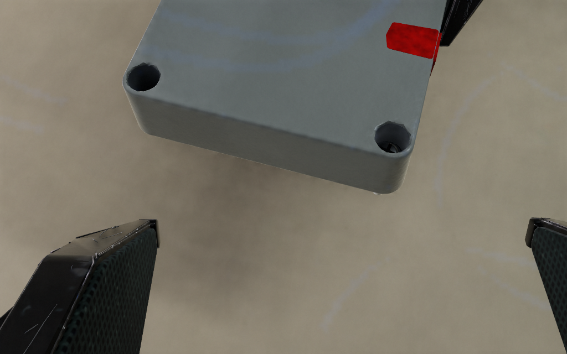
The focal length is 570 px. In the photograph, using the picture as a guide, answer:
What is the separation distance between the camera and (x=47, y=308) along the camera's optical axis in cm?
6.7

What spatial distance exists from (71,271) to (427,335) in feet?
0.482

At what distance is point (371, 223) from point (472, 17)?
0.362 ft

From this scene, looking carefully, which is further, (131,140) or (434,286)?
(131,140)

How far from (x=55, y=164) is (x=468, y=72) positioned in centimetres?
17.2

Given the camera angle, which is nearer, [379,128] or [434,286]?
[379,128]

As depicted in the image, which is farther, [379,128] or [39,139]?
[39,139]

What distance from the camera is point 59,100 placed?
0.232 metres

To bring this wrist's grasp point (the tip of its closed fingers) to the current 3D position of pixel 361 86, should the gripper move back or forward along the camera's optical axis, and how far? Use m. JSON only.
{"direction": "forward", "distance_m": 0.032}

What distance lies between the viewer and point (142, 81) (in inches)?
5.87

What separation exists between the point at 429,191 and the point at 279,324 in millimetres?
75

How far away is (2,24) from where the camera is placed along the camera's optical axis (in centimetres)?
24.9

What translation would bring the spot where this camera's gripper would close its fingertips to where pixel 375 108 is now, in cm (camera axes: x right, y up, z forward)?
(1.1, 2.6, 2.9)

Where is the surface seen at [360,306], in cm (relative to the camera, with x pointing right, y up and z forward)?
(2.7, -4.5, 19.6)

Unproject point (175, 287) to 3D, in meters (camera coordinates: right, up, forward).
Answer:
(-0.038, -0.039, 0.199)

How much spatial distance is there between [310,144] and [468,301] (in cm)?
9.8

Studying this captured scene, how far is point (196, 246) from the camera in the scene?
0.673 feet

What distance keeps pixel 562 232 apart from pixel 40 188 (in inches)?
7.22

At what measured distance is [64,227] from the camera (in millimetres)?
208

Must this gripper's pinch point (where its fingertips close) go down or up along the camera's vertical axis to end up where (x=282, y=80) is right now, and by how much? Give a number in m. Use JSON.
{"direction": "up", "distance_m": 0.034}

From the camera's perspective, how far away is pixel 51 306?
67 mm

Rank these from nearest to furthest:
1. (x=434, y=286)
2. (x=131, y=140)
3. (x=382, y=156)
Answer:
(x=382, y=156)
(x=434, y=286)
(x=131, y=140)

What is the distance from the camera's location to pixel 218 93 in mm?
139

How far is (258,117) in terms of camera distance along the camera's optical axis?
0.445 feet

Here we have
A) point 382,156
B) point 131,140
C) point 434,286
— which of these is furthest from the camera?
point 131,140

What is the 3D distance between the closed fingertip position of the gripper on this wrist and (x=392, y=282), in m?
0.100

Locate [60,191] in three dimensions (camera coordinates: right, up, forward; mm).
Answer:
(-85, -6, 215)
